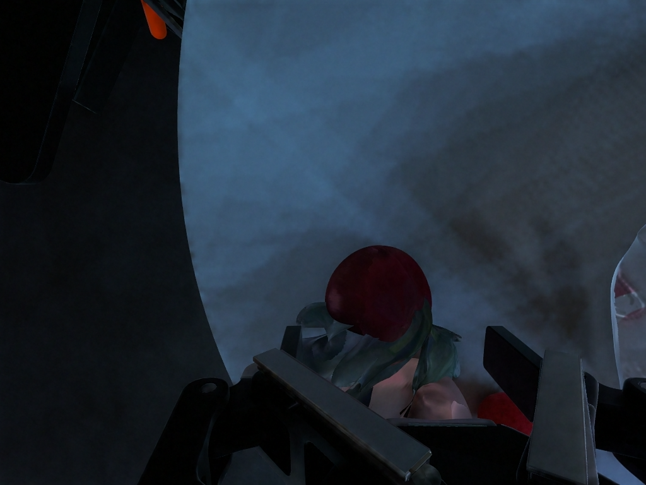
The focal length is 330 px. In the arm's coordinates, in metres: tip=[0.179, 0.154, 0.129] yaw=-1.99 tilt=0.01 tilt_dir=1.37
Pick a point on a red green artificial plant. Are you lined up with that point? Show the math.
Red green artificial plant: at (363, 351)
Going straight down, the gripper lands at: (377, 305)
Error right in the picture: about -0.010 m
Error up in the picture: about -0.027 m
Picture right, in the arm's axes = (cos(yaw), sin(yaw)) = (cos(-1.99), sin(-1.99)) = (-0.407, -0.913)
Picture up, in the arm's axes = (-sin(yaw), cos(yaw)) = (0.913, -0.407)
Move = error right * picture right + error up * picture up = -0.010 * (-0.407, -0.913) + (-0.027) * (0.913, -0.407) = (-0.021, 0.020) m
New position = tip + move = (0.179, 0.154) + (-0.021, 0.020) = (0.158, 0.174) m
Length of the move = sqrt((-0.021)^2 + 0.020^2) = 0.029 m
Lined up (within 0.02 m)? 0.029 >= 0.02, so no
